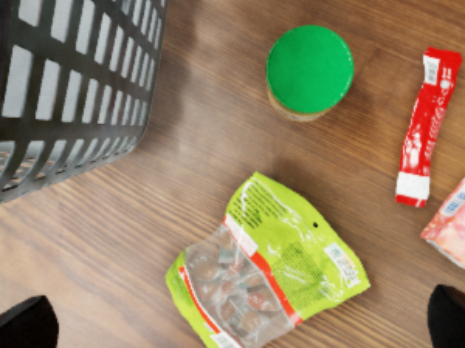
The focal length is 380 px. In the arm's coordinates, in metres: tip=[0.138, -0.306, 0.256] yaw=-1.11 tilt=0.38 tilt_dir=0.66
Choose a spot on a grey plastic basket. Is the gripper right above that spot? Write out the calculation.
Grey plastic basket: pixel (25, 40)
Going straight down, the gripper lands at: (264, 193)
Error right in the picture ≈ -0.083 m
Error up in the picture ≈ 0.082 m
Picture right, in the arm's axes = (cos(yaw), sin(yaw)) = (cos(-1.11), sin(-1.11)) = (0.445, -0.896)
Picture up, in the arm's axes = (-sin(yaw), cos(yaw)) = (0.896, 0.445)
Move = error right * picture right + error up * picture up = -0.083 * (0.445, -0.896) + 0.082 * (0.896, 0.445) = (0.037, 0.111) m
Target = tip + move = (0.138, -0.306) + (0.037, 0.111) = (0.175, -0.195) m
Distance to move = sqrt(0.037^2 + 0.111^2) = 0.117 m
Lined up (within 0.02 m)? 0.117 >= 0.02, so no
